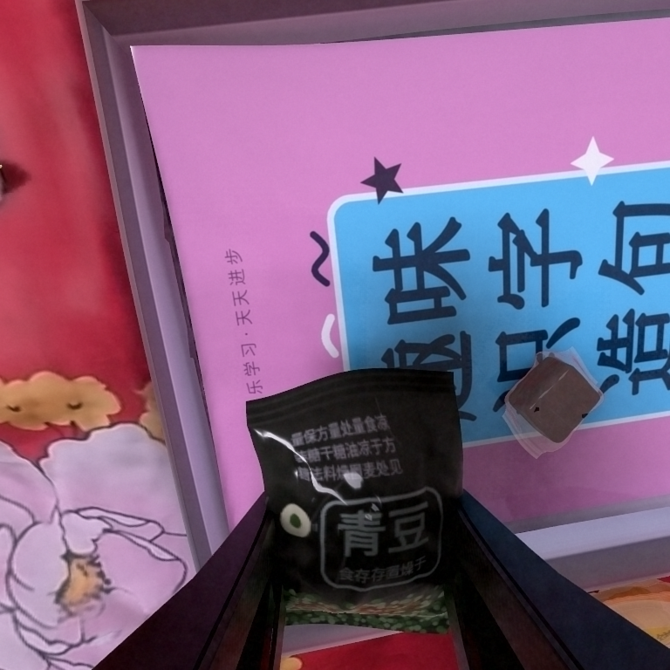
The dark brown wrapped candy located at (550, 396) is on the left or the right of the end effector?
right

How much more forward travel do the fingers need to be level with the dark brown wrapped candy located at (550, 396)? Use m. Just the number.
0.064

